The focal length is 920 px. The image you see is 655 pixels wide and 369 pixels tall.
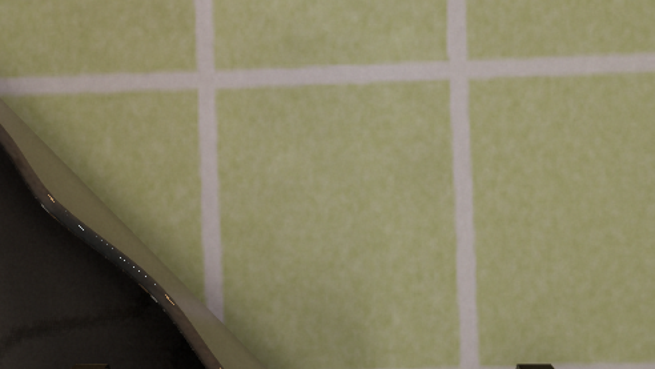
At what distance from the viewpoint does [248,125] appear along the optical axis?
14.5cm

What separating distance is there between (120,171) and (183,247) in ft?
0.051

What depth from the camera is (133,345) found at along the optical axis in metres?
0.143

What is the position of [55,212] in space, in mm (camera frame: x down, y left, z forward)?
(4, 36, 125)

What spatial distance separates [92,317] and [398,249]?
0.159 feet

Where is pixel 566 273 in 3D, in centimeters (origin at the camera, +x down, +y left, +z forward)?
(1.4, -3.7, 14.2)

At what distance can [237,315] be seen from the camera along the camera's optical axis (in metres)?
0.145

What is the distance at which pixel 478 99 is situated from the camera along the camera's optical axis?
142 mm

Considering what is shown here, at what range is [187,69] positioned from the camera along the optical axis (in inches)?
5.73

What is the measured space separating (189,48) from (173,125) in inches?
0.49

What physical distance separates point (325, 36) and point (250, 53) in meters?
0.012

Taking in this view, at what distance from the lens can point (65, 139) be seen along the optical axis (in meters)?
0.147

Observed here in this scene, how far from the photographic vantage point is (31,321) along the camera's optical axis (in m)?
0.144

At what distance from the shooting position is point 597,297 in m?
0.142

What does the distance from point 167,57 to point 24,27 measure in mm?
23

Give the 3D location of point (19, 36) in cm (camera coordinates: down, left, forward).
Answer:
(-2.3, 4.9, 14.7)

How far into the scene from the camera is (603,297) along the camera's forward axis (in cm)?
14.1
